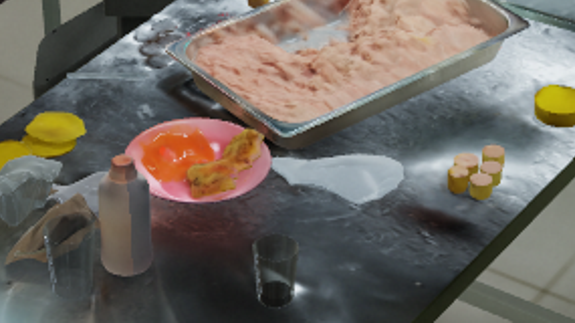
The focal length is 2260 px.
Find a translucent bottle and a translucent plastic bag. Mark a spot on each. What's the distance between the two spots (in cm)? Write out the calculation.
Translucent bottle: pixel (136, 202), depth ≈ 319.8 cm
Translucent plastic bag: pixel (13, 182), depth ≈ 328.4 cm
Offset across the image ≈ 19.1 cm
Depth offset = 328.4 − 319.8 = 8.6 cm
Distance = √(offset across the image² + depth offset²) = √(19.1² + 8.6²) = 20.9 cm
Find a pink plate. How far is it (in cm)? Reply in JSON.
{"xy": [178, 142], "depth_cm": 351.6}
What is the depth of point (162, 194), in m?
3.404
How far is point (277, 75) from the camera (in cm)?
368.6
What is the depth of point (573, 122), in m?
3.635
